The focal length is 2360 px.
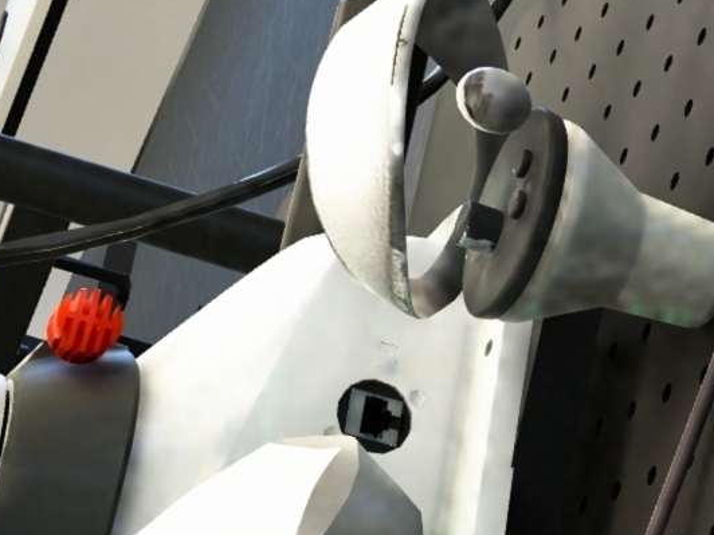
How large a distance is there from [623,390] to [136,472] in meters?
0.15

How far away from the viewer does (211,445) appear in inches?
27.09

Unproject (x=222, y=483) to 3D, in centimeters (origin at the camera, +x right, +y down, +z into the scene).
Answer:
(-2.8, 4.5, 49.2)

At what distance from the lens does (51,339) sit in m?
0.71

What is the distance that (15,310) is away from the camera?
1.05 meters

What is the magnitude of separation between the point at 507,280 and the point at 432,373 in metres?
0.09

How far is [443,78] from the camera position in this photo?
0.88 meters

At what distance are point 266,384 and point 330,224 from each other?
89 mm

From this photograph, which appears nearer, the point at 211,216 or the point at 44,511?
the point at 44,511

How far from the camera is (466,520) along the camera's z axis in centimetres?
68.3

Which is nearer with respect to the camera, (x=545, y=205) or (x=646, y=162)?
(x=545, y=205)

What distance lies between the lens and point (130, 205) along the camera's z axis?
101.5cm

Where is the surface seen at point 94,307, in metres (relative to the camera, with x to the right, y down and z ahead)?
(-0.078, 0.012, 0.702)

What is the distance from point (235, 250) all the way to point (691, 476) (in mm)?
411

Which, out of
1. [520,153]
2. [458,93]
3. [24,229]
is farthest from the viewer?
[24,229]

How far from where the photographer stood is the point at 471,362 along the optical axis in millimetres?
721

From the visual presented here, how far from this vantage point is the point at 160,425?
693mm
